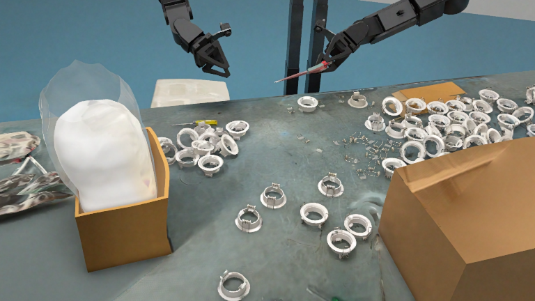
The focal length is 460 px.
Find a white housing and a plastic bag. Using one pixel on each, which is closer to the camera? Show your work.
White housing: at (338, 191), depth ≈ 110.8 cm
Plastic bag: at (91, 103), depth ≈ 90.3 cm
Compare the depths: 90.3 < 110.8
Closer to the camera: plastic bag
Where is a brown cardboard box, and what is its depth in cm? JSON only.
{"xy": [145, 222], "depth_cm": 87.8}
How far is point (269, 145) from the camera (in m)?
1.257
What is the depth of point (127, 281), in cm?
89.8
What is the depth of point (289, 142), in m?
1.272
